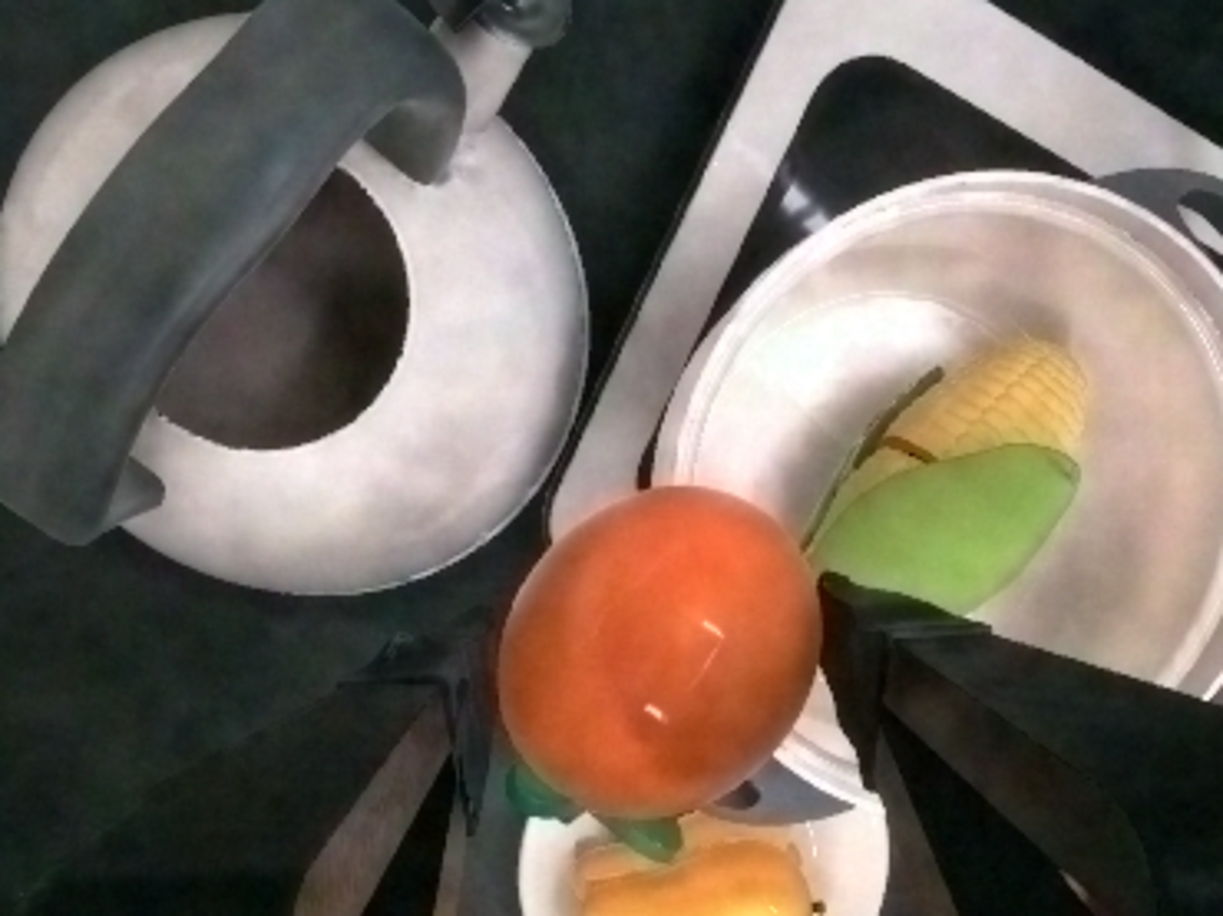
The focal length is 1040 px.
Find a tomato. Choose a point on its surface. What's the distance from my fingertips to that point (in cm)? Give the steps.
Where the fingertips would meet: pixel (652, 602), depth ≈ 14.7 cm
Tomato: pixel (649, 593), depth ≈ 12.2 cm
Ahead = object depth - fingertip depth = 12.2 - 14.7 = -2.5 cm
Right of the fingertips ≈ 0.0 cm
Down from the fingertips ≈ -0.1 cm
Total distance = sqrt(ahead^2 + right^2 + down^2) = sqrt((-2.5)^2 + 0.0^2 + (-0.1)^2) = 2.5 cm
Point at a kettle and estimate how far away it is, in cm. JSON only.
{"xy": [358, 295], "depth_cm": 24.6}
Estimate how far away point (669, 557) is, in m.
0.124
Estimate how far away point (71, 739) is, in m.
0.259
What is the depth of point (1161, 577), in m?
0.215
